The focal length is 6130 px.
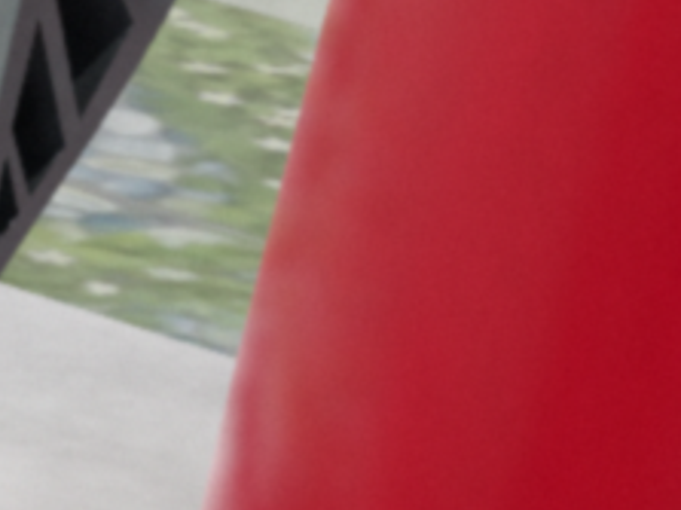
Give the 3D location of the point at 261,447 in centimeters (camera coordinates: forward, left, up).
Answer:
(46.8, 0.6, -1.5)

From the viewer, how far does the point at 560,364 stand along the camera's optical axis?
43.6cm

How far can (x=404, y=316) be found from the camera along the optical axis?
449mm

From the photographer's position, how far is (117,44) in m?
0.61

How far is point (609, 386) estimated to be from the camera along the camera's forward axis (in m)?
0.43

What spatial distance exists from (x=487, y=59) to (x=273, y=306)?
0.04 m

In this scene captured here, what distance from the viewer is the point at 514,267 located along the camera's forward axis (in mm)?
440

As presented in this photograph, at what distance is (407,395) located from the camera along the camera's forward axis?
1.469 ft

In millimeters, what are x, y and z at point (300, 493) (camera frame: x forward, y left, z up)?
(460, 3, -18)

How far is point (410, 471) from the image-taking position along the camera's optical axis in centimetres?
44.7

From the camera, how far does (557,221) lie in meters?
0.44

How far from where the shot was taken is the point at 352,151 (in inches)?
18.14

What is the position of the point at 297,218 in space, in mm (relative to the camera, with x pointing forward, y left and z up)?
(471, 3, 3)
